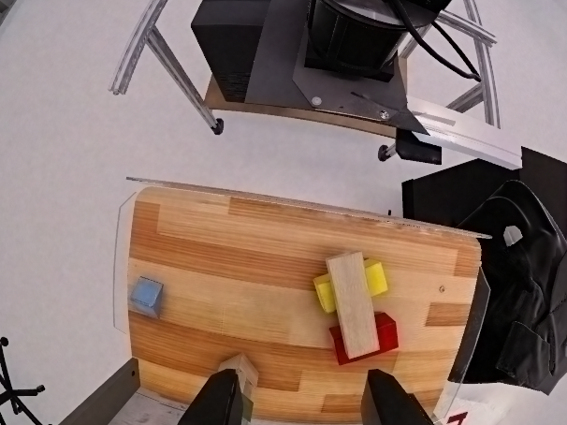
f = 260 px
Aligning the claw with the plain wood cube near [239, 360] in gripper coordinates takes 6 cm to the left and 9 cm down.
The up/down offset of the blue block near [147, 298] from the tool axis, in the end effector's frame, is 3 cm down.
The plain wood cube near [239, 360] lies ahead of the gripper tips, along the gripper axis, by 11 cm.
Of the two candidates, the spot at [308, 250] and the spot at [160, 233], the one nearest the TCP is the spot at [308, 250].
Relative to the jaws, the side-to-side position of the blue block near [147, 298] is 15 cm to the left.
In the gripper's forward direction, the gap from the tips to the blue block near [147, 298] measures 12 cm.
